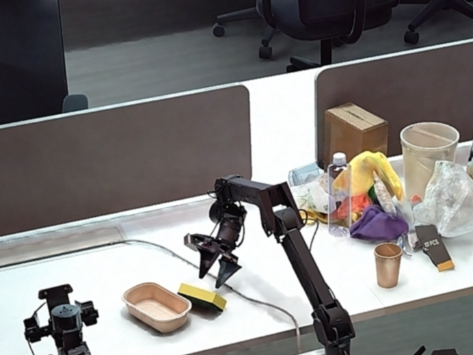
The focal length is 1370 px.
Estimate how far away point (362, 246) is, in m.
3.669
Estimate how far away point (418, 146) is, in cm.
388.8
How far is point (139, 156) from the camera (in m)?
3.768
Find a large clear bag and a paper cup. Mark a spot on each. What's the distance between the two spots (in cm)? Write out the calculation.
Large clear bag: at (465, 204), depth ≈ 353.3 cm
Paper cup: at (388, 258), depth ≈ 343.4 cm
Gap across the image ≈ 25.0 cm
Depth gap = 353.3 − 343.4 = 9.9 cm
Straight-line distance = √(gap across the image² + depth gap²) = √(25.0² + 9.9²) = 26.9 cm
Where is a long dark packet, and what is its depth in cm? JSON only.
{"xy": [436, 254], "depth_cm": 357.8}
